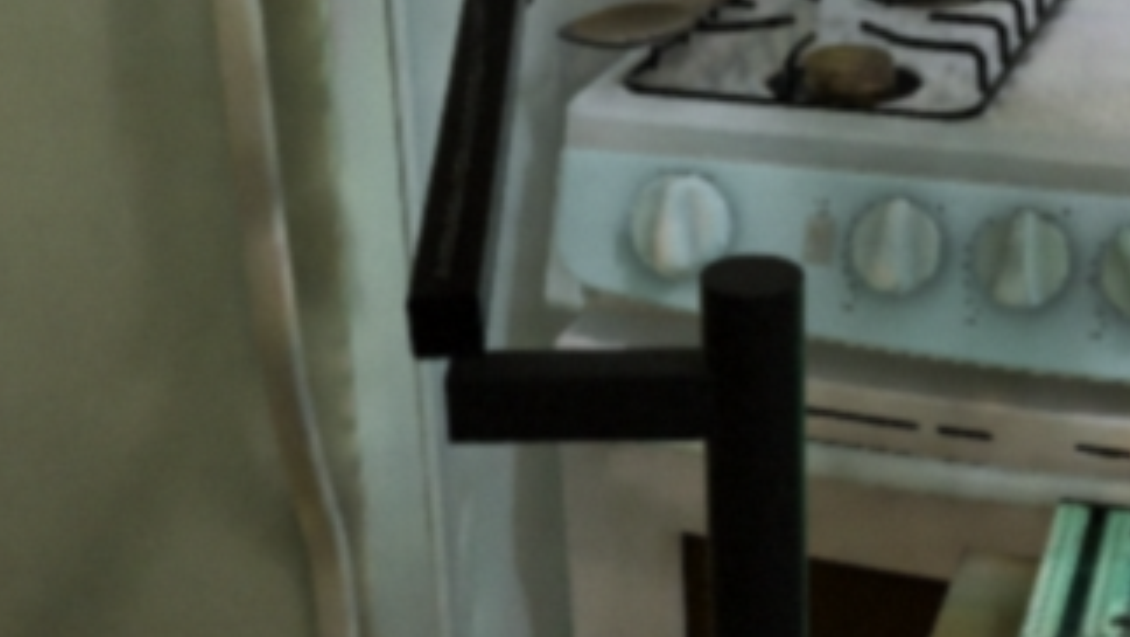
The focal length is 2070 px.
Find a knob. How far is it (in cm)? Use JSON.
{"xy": [1012, 267], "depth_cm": 113.1}
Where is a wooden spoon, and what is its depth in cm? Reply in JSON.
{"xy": [662, 15], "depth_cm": 130.4}
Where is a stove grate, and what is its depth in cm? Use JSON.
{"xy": [981, 71], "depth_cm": 124.4}
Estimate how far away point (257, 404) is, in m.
1.15
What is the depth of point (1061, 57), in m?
1.30
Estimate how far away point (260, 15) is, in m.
1.01
